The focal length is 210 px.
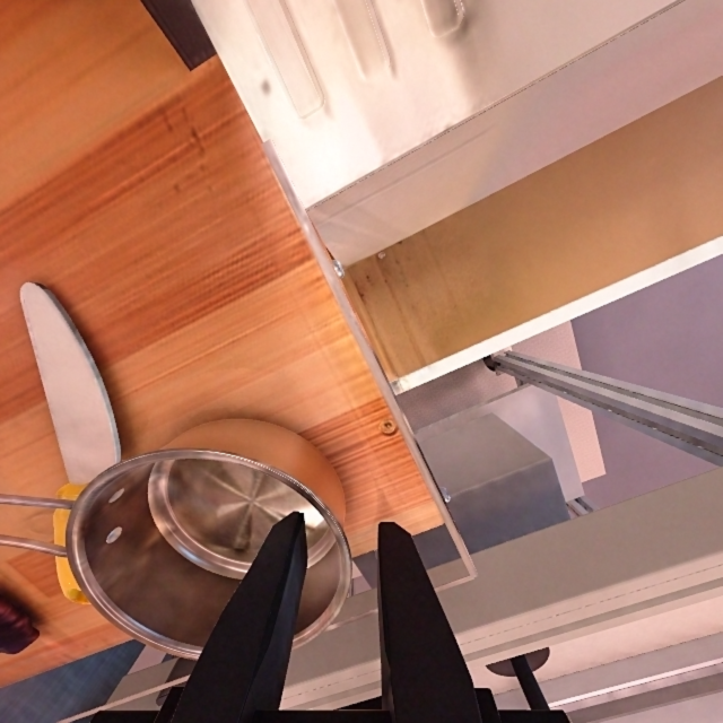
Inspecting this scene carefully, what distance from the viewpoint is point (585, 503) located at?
1.585 feet

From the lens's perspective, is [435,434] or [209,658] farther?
[435,434]

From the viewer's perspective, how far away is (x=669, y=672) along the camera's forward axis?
0.19 m

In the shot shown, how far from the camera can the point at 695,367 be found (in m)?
0.62

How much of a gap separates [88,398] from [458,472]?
1.363 feet

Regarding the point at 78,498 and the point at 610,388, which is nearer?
the point at 78,498

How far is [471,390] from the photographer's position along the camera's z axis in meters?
0.64

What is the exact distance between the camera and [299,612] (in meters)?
0.09

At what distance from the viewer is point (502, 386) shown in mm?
635

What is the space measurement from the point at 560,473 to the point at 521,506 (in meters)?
0.26

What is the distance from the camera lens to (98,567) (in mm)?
77

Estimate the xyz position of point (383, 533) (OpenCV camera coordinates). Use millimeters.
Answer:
(8, 60, 74)

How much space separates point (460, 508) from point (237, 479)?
356 mm

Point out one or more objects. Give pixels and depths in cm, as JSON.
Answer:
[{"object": "white-edged panel", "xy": [632, 282], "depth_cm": 15.2}, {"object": "knife", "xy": [55, 332], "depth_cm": 7.8}]

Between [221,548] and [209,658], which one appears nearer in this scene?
[209,658]

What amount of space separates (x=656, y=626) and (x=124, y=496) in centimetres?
43.7

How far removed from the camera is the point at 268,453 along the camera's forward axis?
0.07 meters

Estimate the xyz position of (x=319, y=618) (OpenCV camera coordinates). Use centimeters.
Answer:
(-1.6, 9.8, 8.1)
